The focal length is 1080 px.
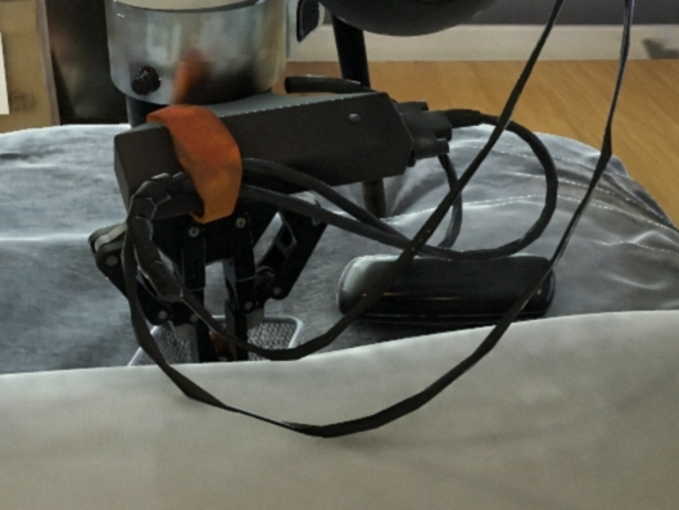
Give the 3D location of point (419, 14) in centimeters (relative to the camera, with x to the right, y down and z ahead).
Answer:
(3.1, -9.3, 42.3)

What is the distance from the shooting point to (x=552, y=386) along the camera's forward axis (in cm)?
41.4

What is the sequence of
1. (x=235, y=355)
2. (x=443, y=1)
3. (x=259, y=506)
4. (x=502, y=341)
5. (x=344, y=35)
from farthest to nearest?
(x=344, y=35) → (x=235, y=355) → (x=502, y=341) → (x=443, y=1) → (x=259, y=506)

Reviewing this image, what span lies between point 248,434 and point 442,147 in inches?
7.18

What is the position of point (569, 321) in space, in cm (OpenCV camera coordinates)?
(9.8, 2.9, 47.2)

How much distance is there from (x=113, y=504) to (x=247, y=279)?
259 millimetres

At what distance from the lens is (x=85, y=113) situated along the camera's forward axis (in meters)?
2.130

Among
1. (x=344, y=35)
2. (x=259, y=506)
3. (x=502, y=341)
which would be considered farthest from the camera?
(x=344, y=35)

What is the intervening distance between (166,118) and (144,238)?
0.228 ft

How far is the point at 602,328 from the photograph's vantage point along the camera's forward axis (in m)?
0.458

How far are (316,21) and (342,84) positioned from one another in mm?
39

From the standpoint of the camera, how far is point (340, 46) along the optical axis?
2.997 ft

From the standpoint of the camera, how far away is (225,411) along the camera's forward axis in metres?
0.403

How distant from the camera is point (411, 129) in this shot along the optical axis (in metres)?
0.505

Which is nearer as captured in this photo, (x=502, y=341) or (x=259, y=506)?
(x=259, y=506)

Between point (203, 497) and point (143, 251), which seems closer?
point (203, 497)

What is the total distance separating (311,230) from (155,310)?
9.7cm

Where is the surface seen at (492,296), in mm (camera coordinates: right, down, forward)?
(108, 29, 782)

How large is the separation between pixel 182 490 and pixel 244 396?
0.197 ft

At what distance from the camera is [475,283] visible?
791 millimetres

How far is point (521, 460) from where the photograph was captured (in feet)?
1.242

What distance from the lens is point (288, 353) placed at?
424 mm
